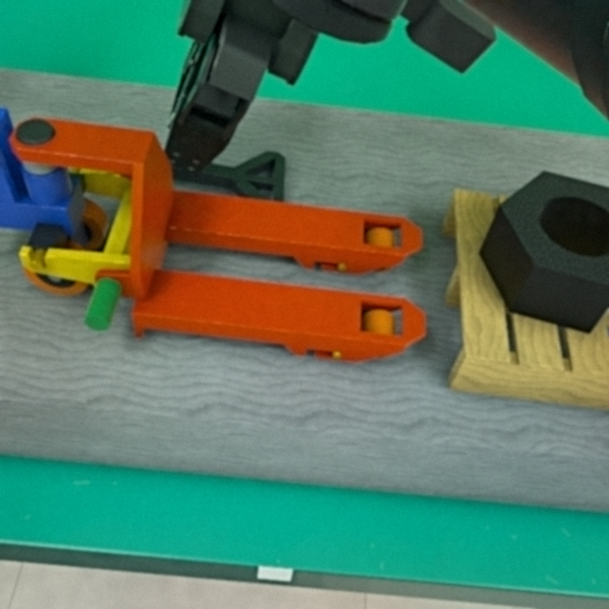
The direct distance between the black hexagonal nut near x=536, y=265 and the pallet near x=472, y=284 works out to 2.1 inches.
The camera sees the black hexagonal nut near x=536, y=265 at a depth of 15.2 inches.
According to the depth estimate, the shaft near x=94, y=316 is 15.0 inches from the camera.
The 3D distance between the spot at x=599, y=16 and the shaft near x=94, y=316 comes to 12.2 inches.
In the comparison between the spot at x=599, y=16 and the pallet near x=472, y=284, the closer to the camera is the spot at x=599, y=16.
